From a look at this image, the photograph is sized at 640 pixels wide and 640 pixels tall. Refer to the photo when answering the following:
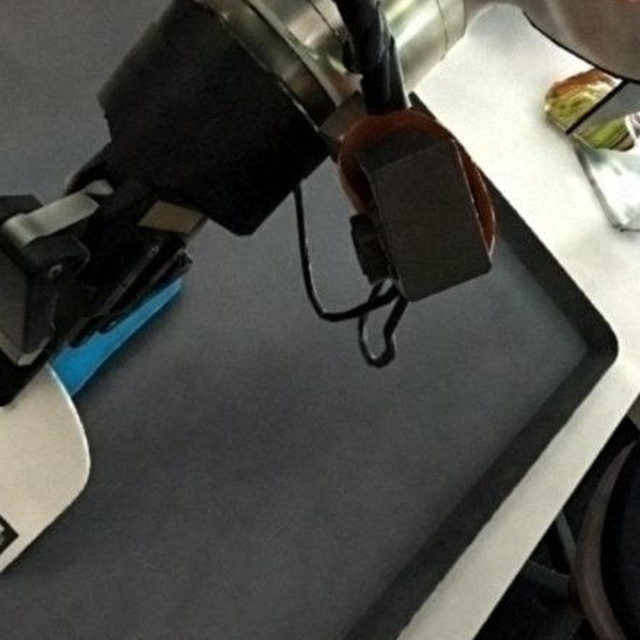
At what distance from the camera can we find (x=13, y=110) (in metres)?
0.350

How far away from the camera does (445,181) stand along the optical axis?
0.138 m

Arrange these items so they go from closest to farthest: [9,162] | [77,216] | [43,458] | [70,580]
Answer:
[77,216] < [43,458] < [70,580] < [9,162]

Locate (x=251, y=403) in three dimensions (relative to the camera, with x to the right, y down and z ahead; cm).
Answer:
(-4.5, 5.4, 33.2)

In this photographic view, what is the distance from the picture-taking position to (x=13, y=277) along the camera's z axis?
0.152m

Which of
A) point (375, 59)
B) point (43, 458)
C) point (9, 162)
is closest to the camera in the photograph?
point (375, 59)

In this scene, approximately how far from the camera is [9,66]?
361mm

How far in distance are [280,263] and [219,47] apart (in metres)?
0.236

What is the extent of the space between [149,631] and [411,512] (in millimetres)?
179

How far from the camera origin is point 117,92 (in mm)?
171

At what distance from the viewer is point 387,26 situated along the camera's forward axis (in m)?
0.140

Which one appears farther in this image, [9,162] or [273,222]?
[273,222]

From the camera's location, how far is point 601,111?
0.444 meters

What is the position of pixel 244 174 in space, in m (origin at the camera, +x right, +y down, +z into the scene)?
(-0.026, -0.048, 0.176)

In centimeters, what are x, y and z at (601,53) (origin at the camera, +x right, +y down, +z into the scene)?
(7.2, -6.9, 14.7)

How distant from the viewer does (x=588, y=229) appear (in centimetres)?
60.9

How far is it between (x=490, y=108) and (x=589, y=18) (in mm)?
536

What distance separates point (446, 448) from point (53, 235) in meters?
0.311

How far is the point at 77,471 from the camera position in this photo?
0.715 ft

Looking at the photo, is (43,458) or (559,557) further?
(559,557)

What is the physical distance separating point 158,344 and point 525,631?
46.62 inches

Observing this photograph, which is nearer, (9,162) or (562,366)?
(9,162)

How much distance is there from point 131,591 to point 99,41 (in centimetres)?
39.7
